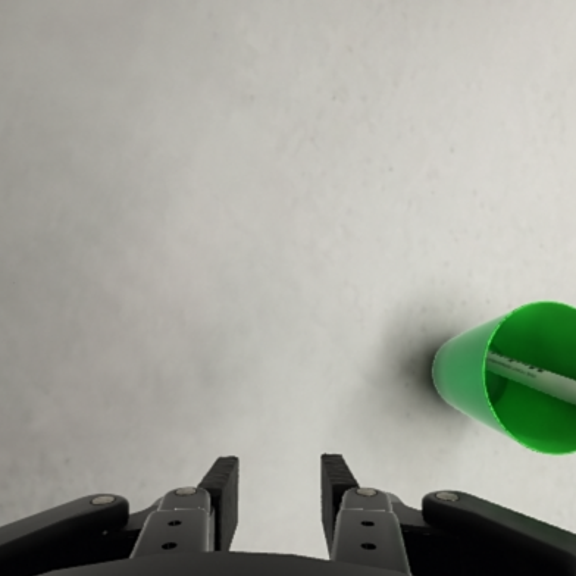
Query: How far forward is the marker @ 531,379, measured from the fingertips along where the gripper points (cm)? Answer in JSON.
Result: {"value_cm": 7.8}
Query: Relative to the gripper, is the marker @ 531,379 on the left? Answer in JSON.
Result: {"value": false}
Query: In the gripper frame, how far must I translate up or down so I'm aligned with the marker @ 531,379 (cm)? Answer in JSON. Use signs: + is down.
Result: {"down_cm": -3.6}
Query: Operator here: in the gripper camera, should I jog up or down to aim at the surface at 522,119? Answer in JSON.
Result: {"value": "up"}
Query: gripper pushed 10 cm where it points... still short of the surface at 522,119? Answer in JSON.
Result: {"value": true}
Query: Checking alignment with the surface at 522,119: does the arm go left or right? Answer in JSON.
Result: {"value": "right"}
